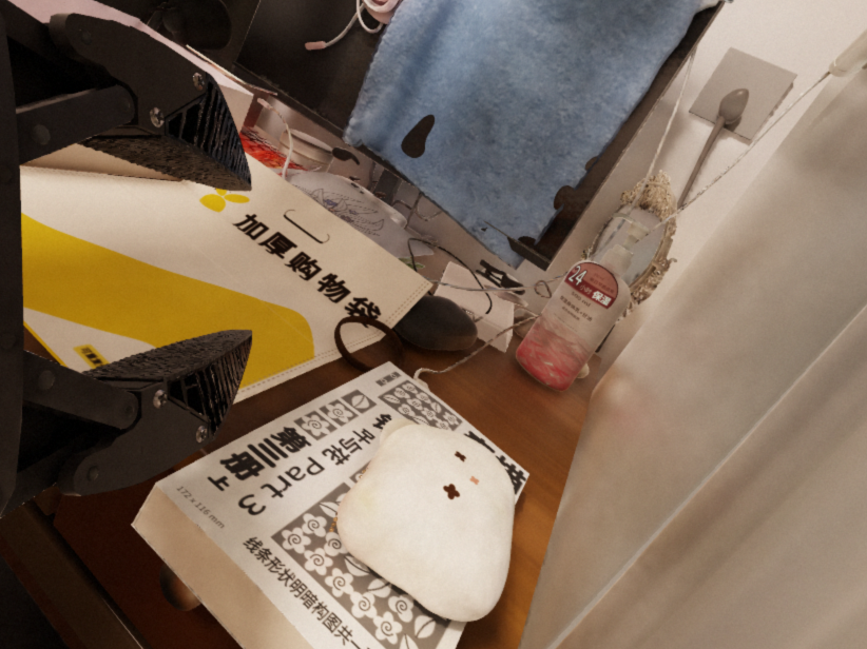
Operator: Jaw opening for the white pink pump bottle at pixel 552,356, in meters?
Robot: Probably around 0.066 m.
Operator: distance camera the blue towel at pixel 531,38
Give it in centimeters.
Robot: Roughly 55.3 cm from the viewpoint.
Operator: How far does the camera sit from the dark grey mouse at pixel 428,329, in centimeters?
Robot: It's 42.2 cm away.
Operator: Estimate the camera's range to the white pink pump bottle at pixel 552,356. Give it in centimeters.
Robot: About 48.6 cm from the camera.
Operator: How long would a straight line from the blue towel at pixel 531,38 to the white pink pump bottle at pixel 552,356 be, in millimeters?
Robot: Straight line: 368 mm.
